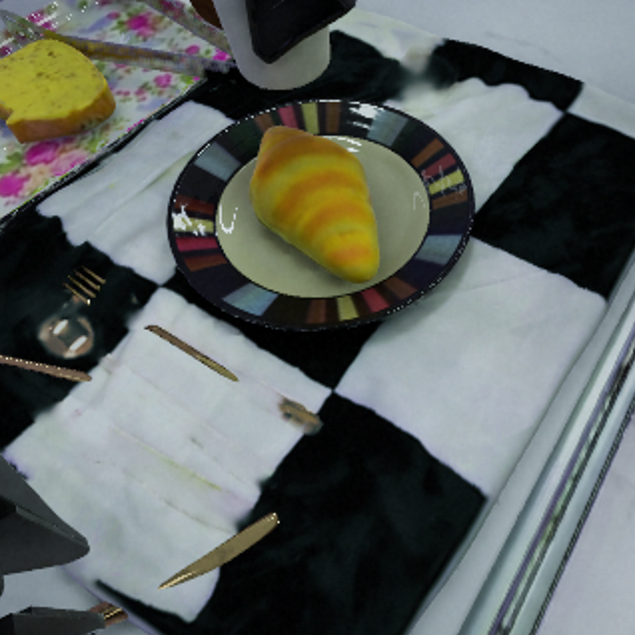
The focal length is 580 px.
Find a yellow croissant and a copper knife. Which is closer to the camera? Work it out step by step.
Yellow croissant: pixel (340, 218), depth ≈ 39.0 cm
Copper knife: pixel (188, 572), depth ≈ 31.2 cm
Compare the depths: 31.2 < 39.0
Answer: copper knife
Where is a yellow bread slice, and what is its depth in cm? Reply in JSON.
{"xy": [44, 102], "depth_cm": 48.6}
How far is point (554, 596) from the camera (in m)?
0.31
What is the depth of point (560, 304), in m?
0.40
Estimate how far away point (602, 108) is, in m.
0.49
